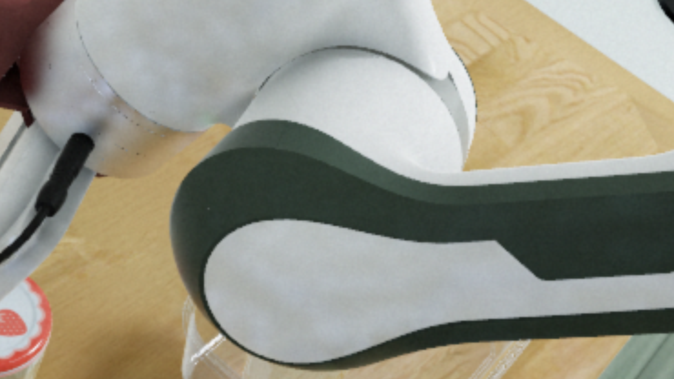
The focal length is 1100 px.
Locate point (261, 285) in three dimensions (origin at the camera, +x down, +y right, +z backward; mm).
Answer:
(33, -27, -387)

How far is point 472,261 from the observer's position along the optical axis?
0.381 metres

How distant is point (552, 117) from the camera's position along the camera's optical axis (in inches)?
46.00

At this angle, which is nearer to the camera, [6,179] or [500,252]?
[500,252]

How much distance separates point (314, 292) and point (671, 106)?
0.961 meters

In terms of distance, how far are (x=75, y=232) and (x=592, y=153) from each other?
0.554 meters

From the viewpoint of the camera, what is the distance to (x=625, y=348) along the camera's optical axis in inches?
89.36

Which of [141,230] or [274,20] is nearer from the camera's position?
[274,20]

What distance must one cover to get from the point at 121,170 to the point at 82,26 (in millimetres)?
72

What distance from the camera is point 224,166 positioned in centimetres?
39.3

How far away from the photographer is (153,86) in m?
0.465

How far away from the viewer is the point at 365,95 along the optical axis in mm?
428

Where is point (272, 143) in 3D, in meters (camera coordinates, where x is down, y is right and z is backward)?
(-0.016, -0.023, -0.390)

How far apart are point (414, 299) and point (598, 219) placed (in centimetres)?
6.9

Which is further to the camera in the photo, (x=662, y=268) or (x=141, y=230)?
(x=141, y=230)

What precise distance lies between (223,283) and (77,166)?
11.5 cm

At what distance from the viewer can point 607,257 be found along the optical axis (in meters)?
0.374

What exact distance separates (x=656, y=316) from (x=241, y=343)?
148 mm

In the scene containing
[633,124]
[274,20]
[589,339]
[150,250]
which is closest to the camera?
[274,20]

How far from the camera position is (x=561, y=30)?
4.265 ft

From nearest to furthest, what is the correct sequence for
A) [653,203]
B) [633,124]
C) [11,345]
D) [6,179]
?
[653,203]
[6,179]
[11,345]
[633,124]

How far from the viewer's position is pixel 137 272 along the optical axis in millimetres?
847

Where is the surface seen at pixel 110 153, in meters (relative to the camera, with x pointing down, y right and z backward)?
(-0.016, -0.102, -0.492)
